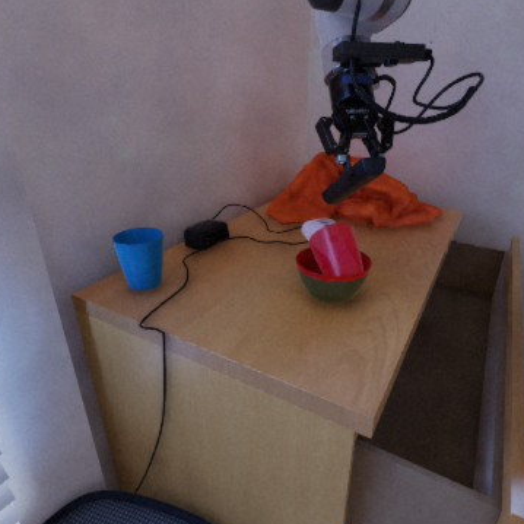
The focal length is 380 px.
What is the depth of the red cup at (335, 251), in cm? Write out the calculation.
Actual span ≈ 8.0 cm
Opposite edges: (328, 226), (342, 275)
Span in pixels = sqrt((342 - 328)^2 + (275 - 226)^2) = 51 px
Depth = focal length * actual span / span in pixels = 380 * 8.0 / 51 = 59.6 cm
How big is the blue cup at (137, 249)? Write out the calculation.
Actual span ≈ 10.5 cm
Opposite edges: (137, 228), (137, 290)
Span in pixels = 290 - 228 = 62 px
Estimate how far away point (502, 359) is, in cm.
58.7
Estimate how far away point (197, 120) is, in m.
0.811
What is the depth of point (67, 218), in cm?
60.8
